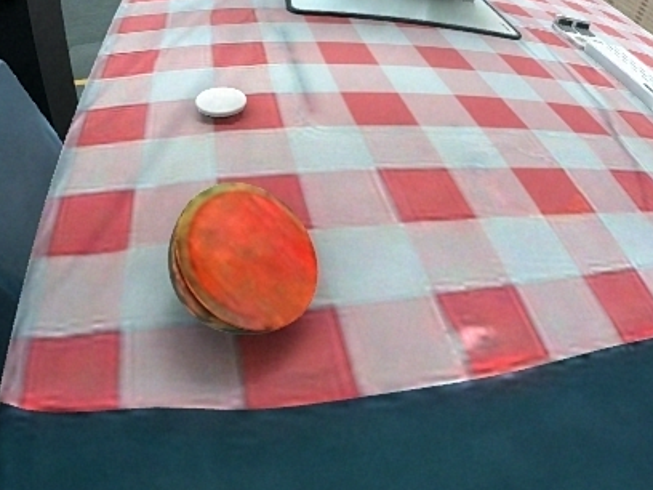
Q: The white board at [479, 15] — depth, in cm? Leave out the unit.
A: 46.0
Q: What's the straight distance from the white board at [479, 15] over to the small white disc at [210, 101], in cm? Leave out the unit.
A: 33.3
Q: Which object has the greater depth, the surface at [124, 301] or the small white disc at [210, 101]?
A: small white disc at [210, 101]
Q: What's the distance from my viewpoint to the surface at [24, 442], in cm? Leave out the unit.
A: 13.5
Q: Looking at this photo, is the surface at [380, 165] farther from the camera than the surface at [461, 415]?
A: yes
